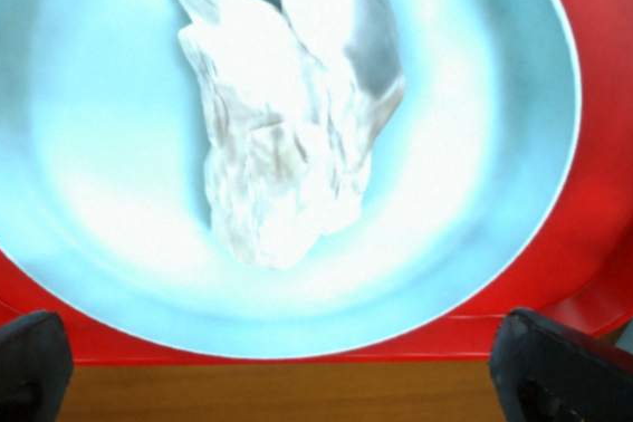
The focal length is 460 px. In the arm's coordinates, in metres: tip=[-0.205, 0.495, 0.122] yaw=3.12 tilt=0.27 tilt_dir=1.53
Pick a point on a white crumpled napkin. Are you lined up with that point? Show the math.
White crumpled napkin: pixel (336, 68)
Spot straight below the gripper: (281, 162)
Gap right in the picture ≈ 0.014 m
Gap up in the picture ≈ 0.025 m
Picture right, in the arm's axes = (cos(yaw), sin(yaw)) = (cos(3.12), sin(3.12)) = (-1.000, 0.022)
Picture up, in the arm's axes = (-sin(yaw), cos(yaw)) = (-0.022, -1.000)
Move = gap right * picture right + gap up * picture up = 0.014 * (-1.000, 0.022) + 0.025 * (-0.022, -1.000) = (-0.015, -0.025) m
New position = tip + move = (-0.205, 0.495) + (-0.015, -0.025) = (-0.220, 0.470) m
Length of the move = sqrt((-0.015)^2 + (-0.025)^2) = 0.029 m
Lined up (within 0.02 m)? 0.029 >= 0.02, so no
